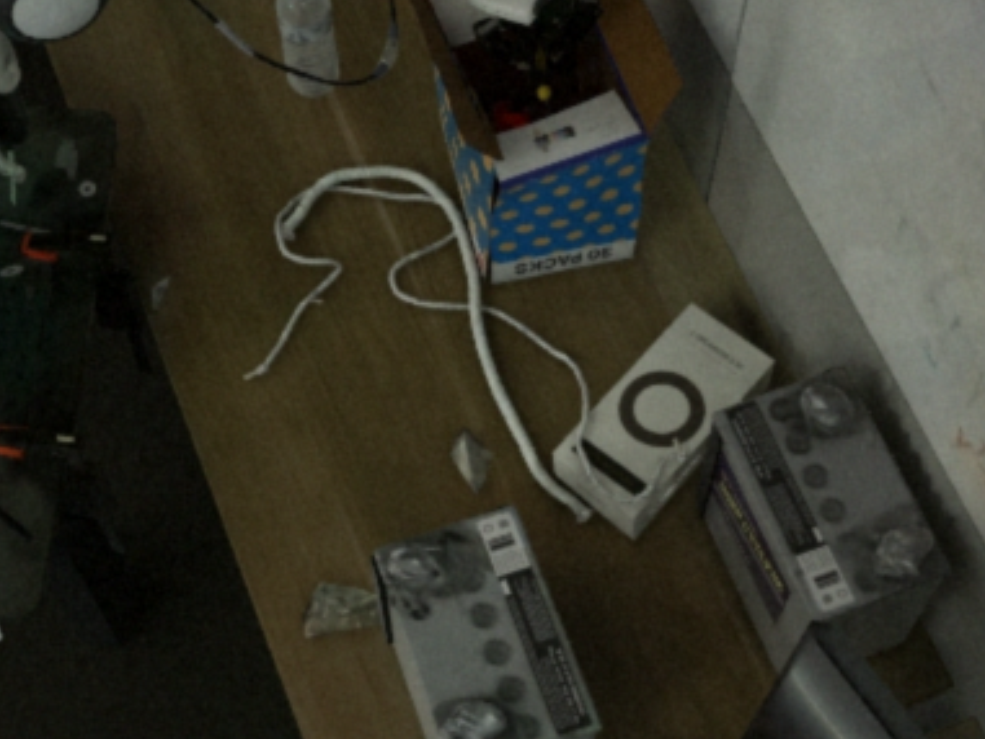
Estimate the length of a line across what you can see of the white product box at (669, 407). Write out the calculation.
Real span: about 24.2 cm
Opposite edges: (589, 501), (735, 333)
Apparent span = sqrt((735 - 589)^2 + (501 - 333)^2) = 223 px
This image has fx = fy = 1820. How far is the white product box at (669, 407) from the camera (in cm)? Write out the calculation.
Depth = focal length * real span / apparent span = 1820 * 24.2 / 223 = 197.5 cm
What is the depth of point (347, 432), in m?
1.956
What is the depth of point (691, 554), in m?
1.887
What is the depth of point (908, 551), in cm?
164.8
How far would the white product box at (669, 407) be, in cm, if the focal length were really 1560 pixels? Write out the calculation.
Depth = focal length * real span / apparent span = 1560 * 24.2 / 223 = 169.3 cm
